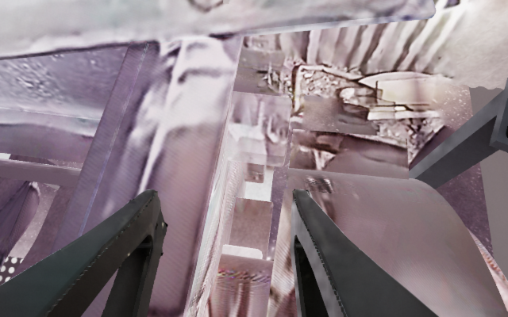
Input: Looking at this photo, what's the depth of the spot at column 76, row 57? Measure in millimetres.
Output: roughly 350 millimetres
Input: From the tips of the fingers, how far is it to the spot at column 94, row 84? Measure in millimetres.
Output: roughly 369 millimetres
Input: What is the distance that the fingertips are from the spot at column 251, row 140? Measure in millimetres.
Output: roughly 278 millimetres
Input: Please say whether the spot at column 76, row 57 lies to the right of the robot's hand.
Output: nope
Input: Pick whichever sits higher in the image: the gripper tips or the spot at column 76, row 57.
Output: the spot at column 76, row 57
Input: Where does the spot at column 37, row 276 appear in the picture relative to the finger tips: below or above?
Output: below
